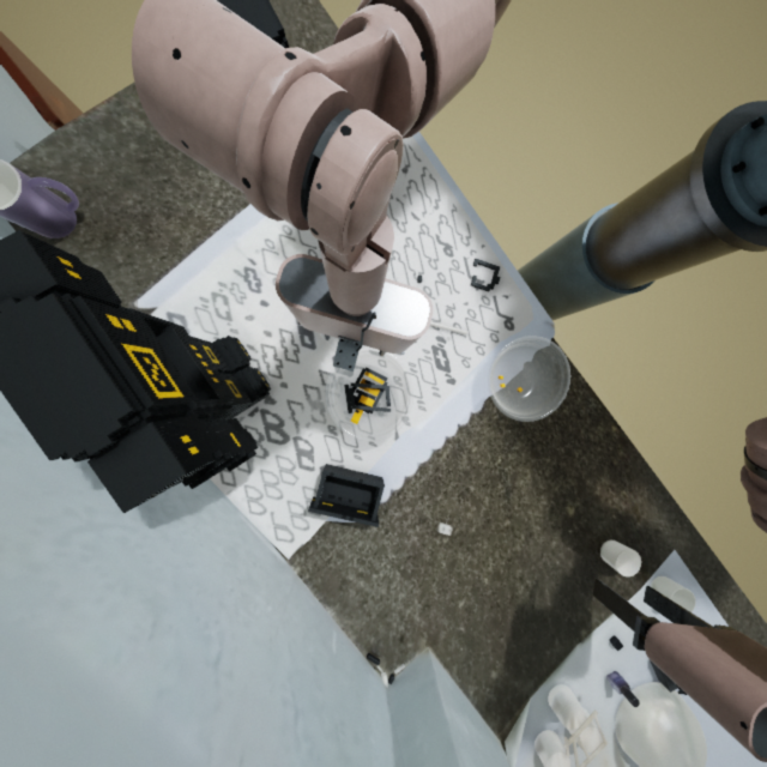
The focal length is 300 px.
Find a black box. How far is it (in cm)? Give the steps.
Pixel: (339, 495)
Opposite edges: (319, 488), (379, 501)
Span in the image = sqrt((379 - 319)^2 + (501 - 488)^2) = 61 px
Actual span: about 10.7 cm
Distance = focal length * actual span / span in the image = 300 * 10.7 / 61 = 52.6 cm
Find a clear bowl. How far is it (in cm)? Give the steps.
Pixel: (538, 373)
Opposite edges: (498, 409), (559, 348)
Span in the image = sqrt((559 - 498)^2 + (409 - 348)^2) = 86 px
Actual span: about 15.6 cm
Distance = focal length * actual span / span in the image = 300 * 15.6 / 86 = 54.4 cm
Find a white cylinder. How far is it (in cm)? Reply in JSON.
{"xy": [614, 554], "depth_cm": 56.0}
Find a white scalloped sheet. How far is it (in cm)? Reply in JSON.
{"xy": [451, 415], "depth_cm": 56.8}
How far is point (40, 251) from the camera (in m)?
0.24
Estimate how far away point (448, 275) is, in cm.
56.9
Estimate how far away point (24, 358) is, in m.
0.23
